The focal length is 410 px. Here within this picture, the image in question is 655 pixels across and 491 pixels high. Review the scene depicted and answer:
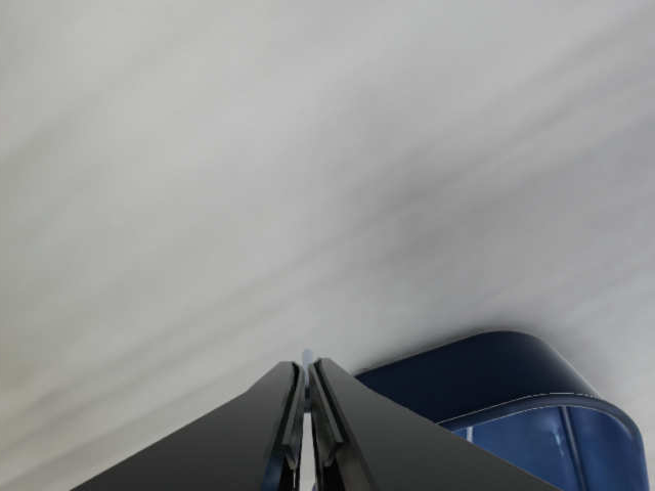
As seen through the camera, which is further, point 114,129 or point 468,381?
point 468,381

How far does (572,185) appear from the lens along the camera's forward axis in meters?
0.206

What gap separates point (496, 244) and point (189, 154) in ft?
0.526

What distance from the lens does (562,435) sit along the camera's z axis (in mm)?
281

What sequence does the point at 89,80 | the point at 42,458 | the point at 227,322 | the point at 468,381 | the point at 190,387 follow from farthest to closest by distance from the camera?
the point at 42,458 → the point at 190,387 → the point at 227,322 → the point at 468,381 → the point at 89,80

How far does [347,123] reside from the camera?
0.187 m

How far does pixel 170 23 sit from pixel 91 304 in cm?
15.3

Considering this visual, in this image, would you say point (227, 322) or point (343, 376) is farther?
point (227, 322)

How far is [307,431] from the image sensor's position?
27.4 cm

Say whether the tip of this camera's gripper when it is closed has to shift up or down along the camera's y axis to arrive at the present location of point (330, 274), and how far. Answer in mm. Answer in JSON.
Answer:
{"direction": "up", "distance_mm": 23}

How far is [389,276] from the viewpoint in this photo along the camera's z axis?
0.736 feet

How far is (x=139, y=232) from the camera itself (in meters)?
0.206

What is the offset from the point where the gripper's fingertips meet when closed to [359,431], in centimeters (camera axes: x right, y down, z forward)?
(1.0, -1.3, -5.5)

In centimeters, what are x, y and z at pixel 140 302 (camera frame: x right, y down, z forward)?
(-10.4, 3.2, 22.4)

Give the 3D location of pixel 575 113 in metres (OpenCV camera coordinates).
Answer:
(0.111, -0.059, 0.191)

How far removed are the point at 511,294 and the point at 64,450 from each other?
0.307 meters

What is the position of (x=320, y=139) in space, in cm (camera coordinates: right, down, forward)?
(-0.3, -4.9, 19.0)

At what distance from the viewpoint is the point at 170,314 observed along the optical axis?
22.9 centimetres

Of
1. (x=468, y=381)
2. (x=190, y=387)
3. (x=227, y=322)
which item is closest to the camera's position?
(x=468, y=381)

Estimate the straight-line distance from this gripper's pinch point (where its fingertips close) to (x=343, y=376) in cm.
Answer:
2.9

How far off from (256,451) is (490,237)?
0.632 feet

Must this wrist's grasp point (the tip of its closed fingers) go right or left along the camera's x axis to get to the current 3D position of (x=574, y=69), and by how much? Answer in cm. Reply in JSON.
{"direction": "right", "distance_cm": 11.1}

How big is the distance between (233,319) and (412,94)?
0.491 feet

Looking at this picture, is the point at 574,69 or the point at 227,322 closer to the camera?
the point at 574,69

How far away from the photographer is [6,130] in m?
0.180

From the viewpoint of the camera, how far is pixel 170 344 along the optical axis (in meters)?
0.238

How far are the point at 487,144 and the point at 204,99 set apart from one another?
0.429 feet
